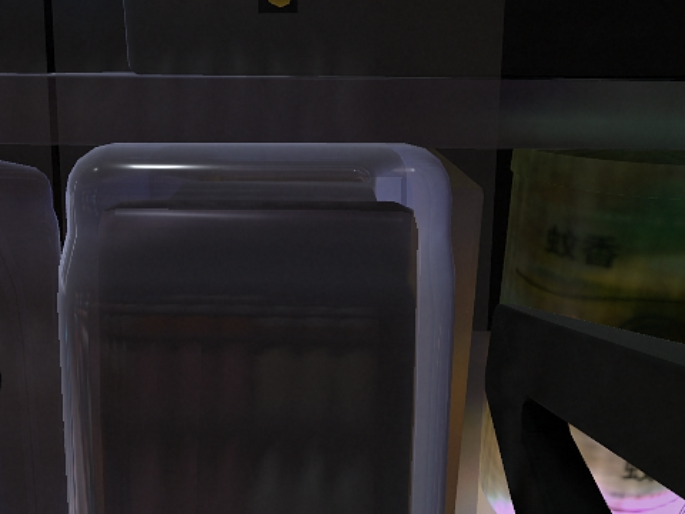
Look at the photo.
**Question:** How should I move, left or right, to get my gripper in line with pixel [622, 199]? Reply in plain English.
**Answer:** Right, I think.

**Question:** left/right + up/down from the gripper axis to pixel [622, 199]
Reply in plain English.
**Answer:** You'd move 14.9cm right and 3.4cm down.

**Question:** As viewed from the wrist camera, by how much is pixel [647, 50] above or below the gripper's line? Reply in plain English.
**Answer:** I'd say 2.9cm up.

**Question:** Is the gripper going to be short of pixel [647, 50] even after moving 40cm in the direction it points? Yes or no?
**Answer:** No

